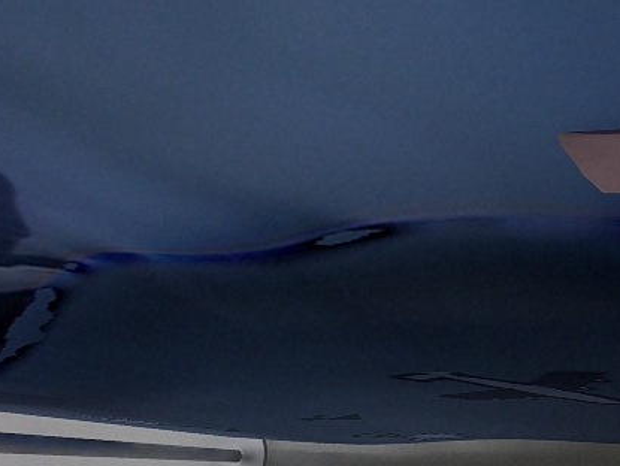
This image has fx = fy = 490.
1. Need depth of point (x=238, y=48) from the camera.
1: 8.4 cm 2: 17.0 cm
1
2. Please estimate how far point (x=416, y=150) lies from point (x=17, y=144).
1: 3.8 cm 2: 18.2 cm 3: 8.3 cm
3
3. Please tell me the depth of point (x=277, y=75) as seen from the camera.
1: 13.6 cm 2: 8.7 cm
2
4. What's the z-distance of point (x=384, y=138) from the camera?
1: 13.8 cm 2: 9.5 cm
2
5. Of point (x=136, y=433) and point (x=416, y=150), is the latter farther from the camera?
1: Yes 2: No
2
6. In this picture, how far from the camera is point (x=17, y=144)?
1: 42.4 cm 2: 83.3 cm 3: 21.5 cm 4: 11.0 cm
4
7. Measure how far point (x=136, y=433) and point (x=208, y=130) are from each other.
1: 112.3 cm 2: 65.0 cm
1
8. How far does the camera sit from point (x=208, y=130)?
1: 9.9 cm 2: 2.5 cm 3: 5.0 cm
1
